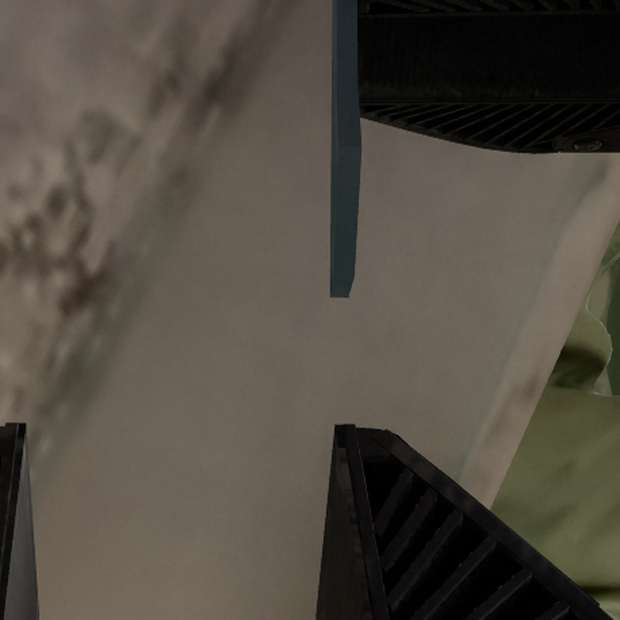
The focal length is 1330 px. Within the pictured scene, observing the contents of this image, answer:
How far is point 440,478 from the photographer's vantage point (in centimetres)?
11.1

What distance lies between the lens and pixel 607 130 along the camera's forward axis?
0.24 m

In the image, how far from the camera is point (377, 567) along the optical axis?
0.338 ft

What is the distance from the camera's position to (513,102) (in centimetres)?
22.8

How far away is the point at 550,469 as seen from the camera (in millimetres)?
1482

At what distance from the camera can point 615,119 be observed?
239 mm

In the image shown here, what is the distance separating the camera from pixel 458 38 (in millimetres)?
230

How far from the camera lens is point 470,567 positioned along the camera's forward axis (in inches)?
4.09

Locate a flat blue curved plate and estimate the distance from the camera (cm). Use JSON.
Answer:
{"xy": [345, 180], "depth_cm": 17.3}

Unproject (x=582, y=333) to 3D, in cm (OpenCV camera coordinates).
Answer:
(31.8, 3.0, 161.1)

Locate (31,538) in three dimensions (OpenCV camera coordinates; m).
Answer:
(-0.025, 0.021, 0.119)

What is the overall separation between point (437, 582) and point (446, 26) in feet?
0.47
